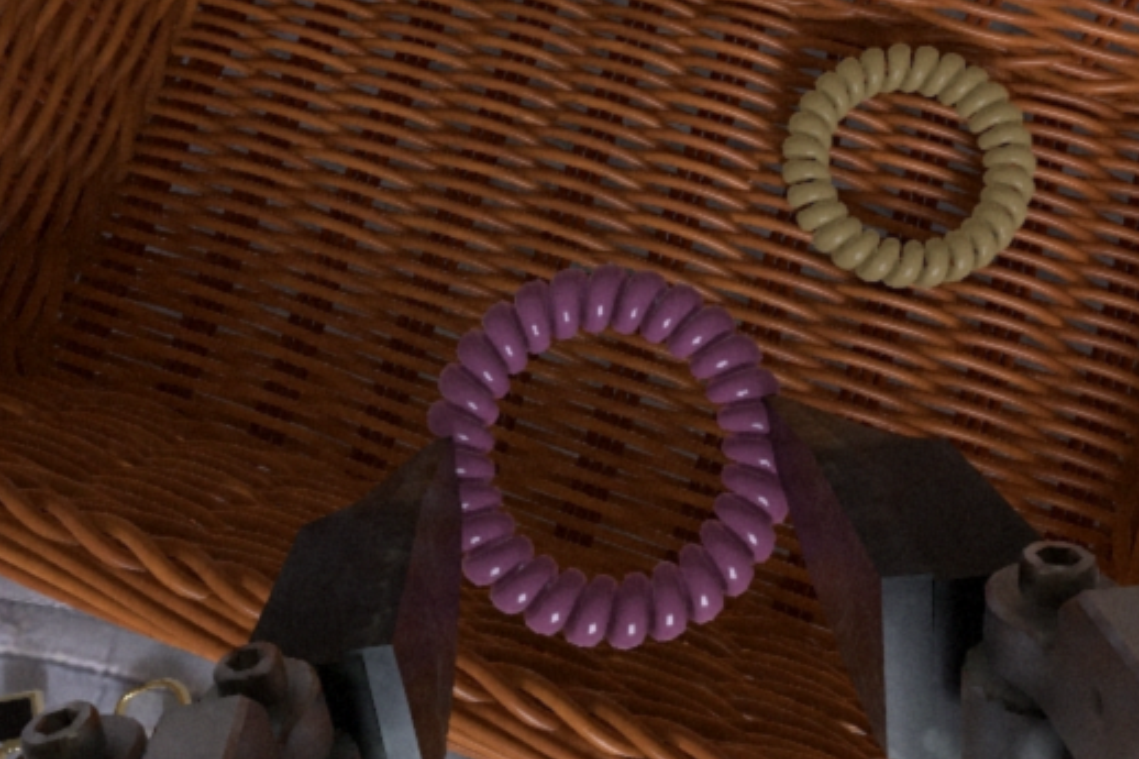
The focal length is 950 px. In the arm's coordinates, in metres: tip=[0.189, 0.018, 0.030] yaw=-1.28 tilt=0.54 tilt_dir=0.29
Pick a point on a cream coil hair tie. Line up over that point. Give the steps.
Cream coil hair tie: pixel (832, 91)
Where the gripper would land: (608, 476)
Gap right in the picture ≈ 0.060 m
Gap up in the picture ≈ 0.074 m
Picture right, in the arm's axes = (cos(yaw), sin(yaw)) = (cos(-1.28), sin(-1.28)) = (0.287, -0.958)
Picture up, in the arm's axes = (-sin(yaw), cos(yaw)) = (0.958, 0.287)
Move = gap right * picture right + gap up * picture up = 0.060 * (0.287, -0.958) + 0.074 * (0.958, 0.287) = (0.088, -0.036) m
Target = tip + move = (0.189, 0.018) + (0.088, -0.036) = (0.277, -0.018) m
Length of the move = sqrt(0.088^2 + (-0.036)^2) = 0.095 m
Lined up before moving (within 0.02 m)? 0.095 >= 0.02, so no
